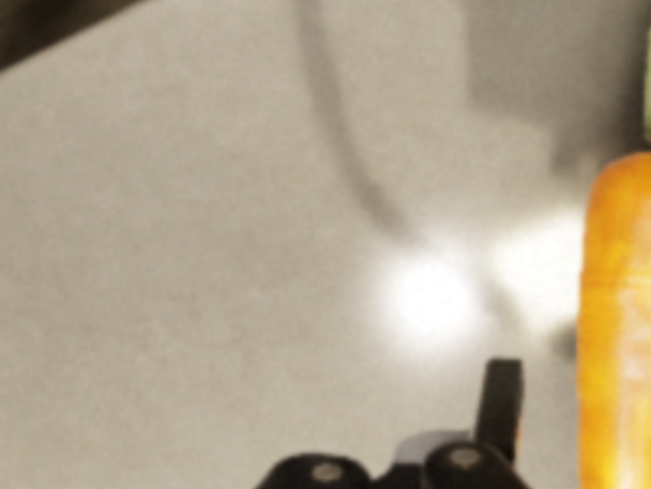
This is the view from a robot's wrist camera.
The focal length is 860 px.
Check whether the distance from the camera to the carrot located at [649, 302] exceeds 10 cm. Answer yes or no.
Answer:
Yes.
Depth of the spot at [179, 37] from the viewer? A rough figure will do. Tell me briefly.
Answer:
Roughly 25 cm from the viewpoint.
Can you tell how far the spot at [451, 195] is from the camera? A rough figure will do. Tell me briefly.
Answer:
The camera is 25 cm from the spot at [451, 195].
